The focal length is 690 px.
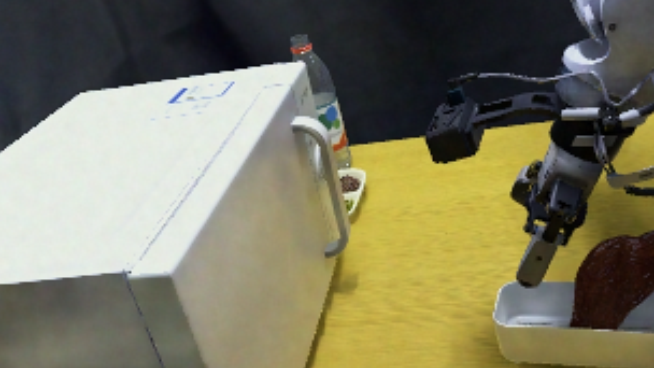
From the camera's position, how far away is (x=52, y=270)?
18.75 inches

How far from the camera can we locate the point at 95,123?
0.751 meters

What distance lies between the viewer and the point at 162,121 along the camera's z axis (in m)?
0.709

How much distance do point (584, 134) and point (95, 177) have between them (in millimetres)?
409

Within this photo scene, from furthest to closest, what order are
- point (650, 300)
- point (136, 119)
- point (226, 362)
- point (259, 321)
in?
point (136, 119)
point (650, 300)
point (259, 321)
point (226, 362)

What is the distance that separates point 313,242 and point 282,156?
11.7 centimetres

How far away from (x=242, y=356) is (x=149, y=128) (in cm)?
27.2

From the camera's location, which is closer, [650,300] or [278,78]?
[650,300]

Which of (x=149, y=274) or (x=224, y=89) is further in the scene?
(x=224, y=89)

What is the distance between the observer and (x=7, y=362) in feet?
1.681

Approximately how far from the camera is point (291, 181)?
27.88 inches

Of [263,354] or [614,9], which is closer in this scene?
[614,9]

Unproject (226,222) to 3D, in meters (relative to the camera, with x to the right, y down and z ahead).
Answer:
(-0.077, 0.030, 0.539)

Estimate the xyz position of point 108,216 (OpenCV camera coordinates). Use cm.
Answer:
(-16.5, 2.5, 53.0)

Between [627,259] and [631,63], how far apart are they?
0.229 metres

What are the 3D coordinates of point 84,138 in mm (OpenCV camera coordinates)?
(-244, -45, 713)

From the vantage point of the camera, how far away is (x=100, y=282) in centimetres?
46.1

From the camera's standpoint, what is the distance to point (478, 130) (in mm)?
561

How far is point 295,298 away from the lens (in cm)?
68.0

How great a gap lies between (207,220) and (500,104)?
0.253 metres

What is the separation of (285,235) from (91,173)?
18.4 centimetres

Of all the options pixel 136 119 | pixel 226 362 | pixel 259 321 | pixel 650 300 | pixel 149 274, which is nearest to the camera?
pixel 149 274

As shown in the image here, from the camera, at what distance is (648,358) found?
0.588 m
